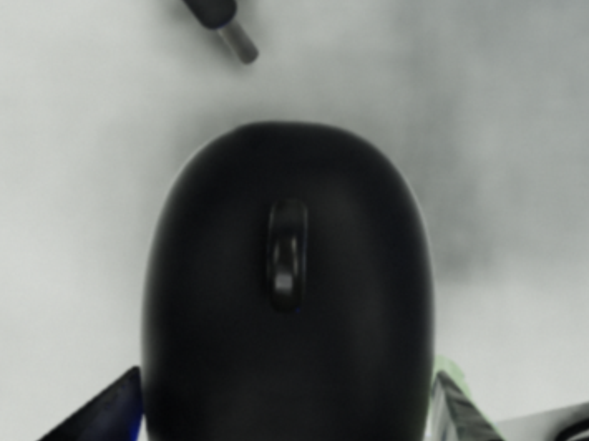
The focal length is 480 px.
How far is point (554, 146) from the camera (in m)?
0.122
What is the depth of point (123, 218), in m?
0.124
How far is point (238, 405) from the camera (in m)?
0.082
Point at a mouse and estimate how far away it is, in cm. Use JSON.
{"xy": [254, 347], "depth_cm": 8.1}
